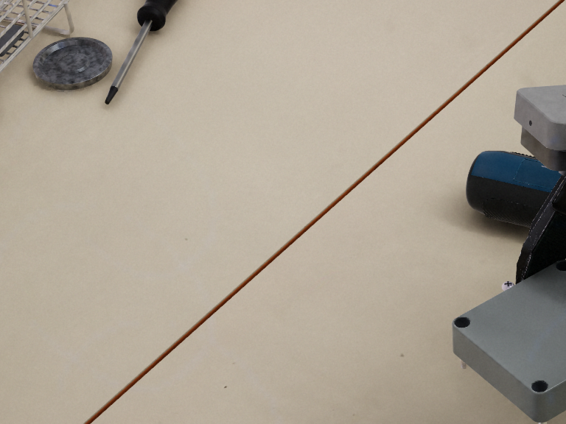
> What's the z-distance of pixel (337, 302) from the camera? In m, please. Return JSON.
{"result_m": 1.35}
> Estimate the distance between the camera and the grey lid located at (542, 358). In m, please. Return JSON.
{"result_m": 1.16}
> Can you tell how far the wire rack located at (60, 6) is from the camera? In m, please. Return JSON.
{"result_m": 1.57}
> Compute the depth of the small grey round disc located at (51, 69) in camera coordinates. In m, please. Return JSON.
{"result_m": 1.56}
> Which is nearer in depth, pixel (292, 384) or pixel (306, 30)? Return JSON.
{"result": "pixel (292, 384)"}
> How far is it from the small grey round disc located at (51, 69) over to the wire rack located at (60, 6)? In m, please. Return JSON.
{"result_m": 0.05}
